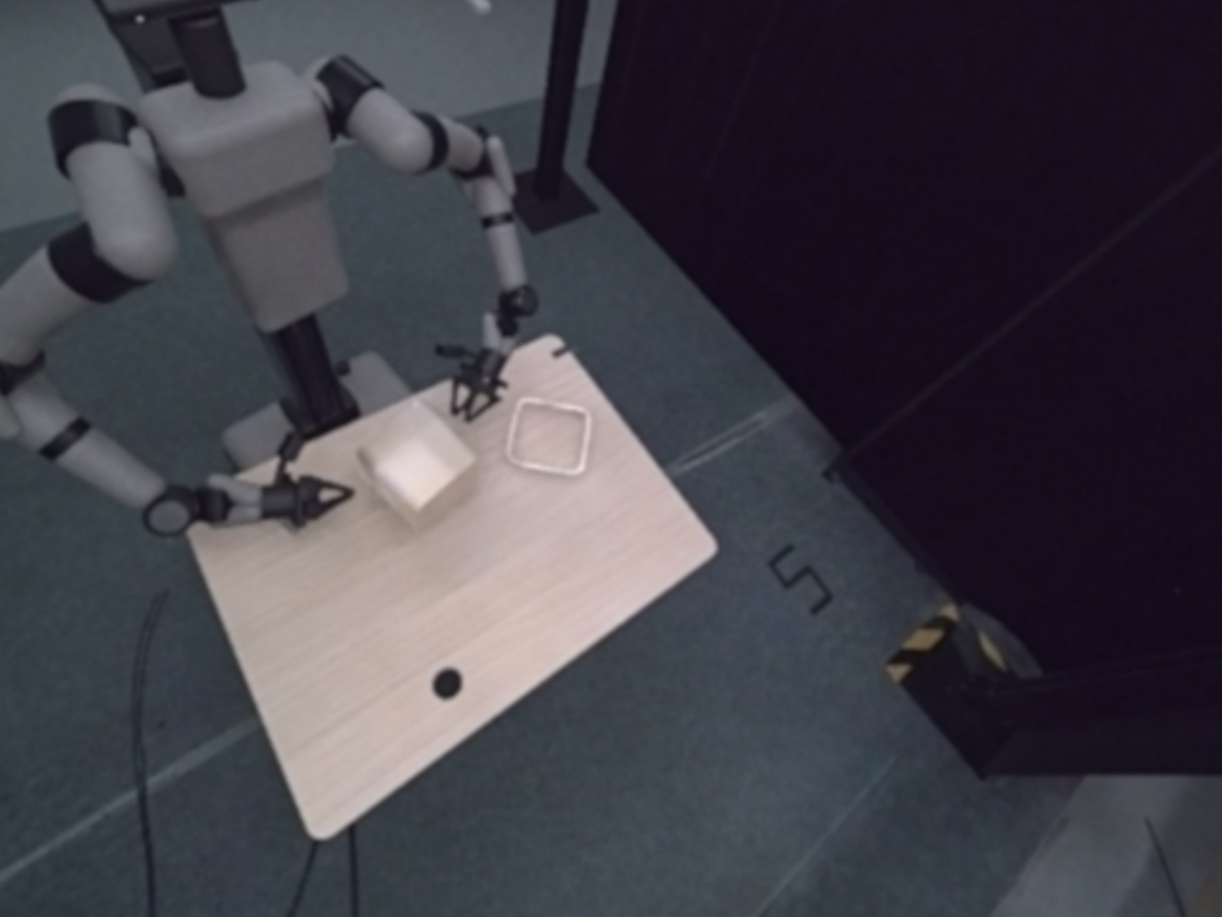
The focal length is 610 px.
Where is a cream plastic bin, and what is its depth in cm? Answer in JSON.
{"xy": [410, 481], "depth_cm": 100.6}
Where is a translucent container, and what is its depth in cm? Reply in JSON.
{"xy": [389, 440], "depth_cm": 102.6}
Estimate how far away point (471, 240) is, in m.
2.340
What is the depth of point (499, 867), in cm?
136.2
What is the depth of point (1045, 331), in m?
1.314
